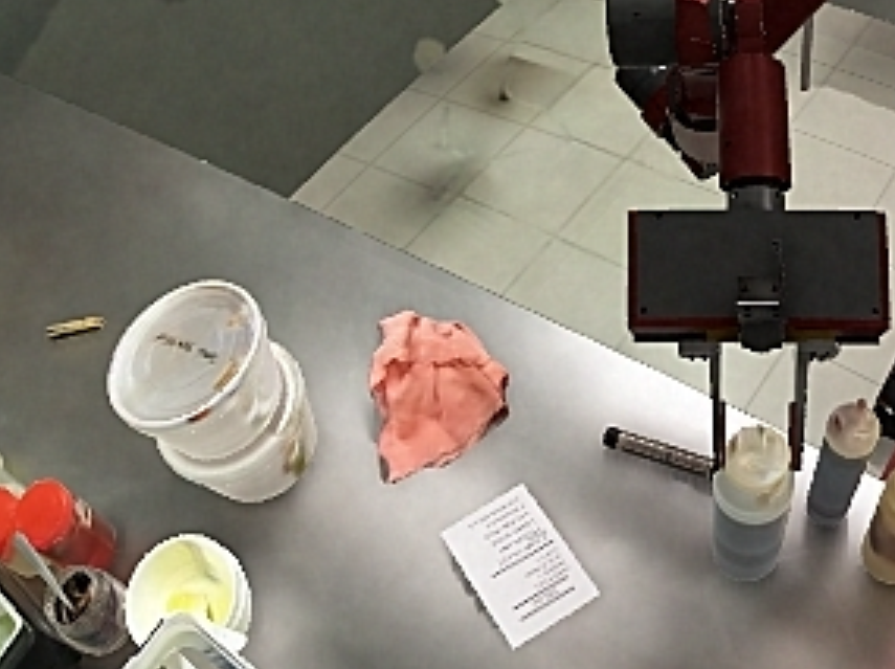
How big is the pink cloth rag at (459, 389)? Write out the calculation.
Real size ≈ 11.9 cm
Endpoints: (374, 399), (508, 384)
Size in the image = sqrt((508 - 374)^2 + (399 - 384)^2) = 135 px
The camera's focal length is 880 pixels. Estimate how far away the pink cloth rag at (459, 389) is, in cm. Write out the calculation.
Distance from the camera = focal length * real size / size in the image = 880 * 11.9 / 135 = 77.6 cm
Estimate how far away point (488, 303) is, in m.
0.835
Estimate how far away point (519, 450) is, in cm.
74.5
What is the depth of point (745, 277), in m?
0.513
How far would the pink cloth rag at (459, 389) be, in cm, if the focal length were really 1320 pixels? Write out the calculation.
Distance from the camera = focal length * real size / size in the image = 1320 * 11.9 / 135 = 116.4 cm
